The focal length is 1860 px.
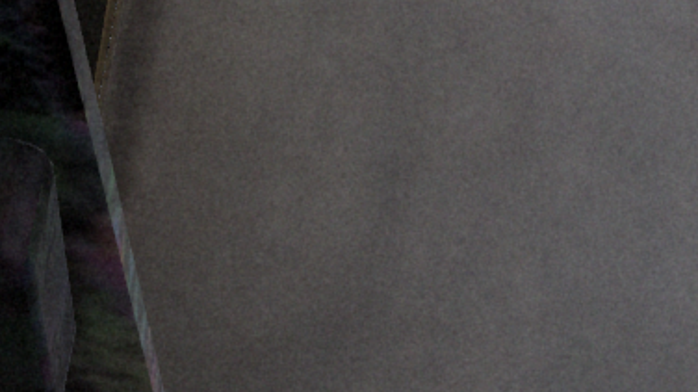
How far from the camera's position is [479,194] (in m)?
0.50

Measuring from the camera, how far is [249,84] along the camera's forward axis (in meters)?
0.53

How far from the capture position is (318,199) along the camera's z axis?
0.51m

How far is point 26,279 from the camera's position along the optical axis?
194 millimetres

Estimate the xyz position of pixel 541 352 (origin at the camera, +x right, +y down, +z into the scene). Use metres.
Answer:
(0.049, 0.040, 0.474)

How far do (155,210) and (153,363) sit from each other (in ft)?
0.80

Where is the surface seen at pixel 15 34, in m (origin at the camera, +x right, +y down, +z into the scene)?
(-0.035, -0.017, 0.195)

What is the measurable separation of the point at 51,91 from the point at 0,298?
0.077 ft

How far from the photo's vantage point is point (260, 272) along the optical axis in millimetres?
498

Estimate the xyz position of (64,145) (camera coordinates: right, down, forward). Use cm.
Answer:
(-3.3, -0.6, 21.5)

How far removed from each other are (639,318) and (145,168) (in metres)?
0.15

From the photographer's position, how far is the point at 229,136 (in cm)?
52.5

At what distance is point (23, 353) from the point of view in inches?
8.35

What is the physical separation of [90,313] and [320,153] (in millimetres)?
260

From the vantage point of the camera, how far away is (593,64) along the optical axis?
0.52m

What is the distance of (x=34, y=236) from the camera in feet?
0.64

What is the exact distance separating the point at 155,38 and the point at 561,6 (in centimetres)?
12.0
